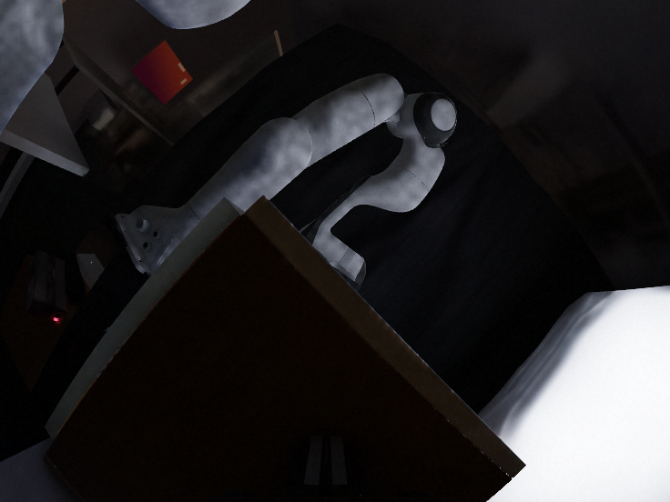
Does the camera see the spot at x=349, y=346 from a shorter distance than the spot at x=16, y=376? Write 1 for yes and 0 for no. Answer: 1
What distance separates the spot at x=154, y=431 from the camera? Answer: 4.5 inches
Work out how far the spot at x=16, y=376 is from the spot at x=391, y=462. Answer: 35.6 inches
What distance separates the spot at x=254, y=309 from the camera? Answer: 4.7 inches
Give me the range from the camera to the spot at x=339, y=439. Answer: 4.3 inches
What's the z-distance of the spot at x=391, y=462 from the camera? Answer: 4.6 inches
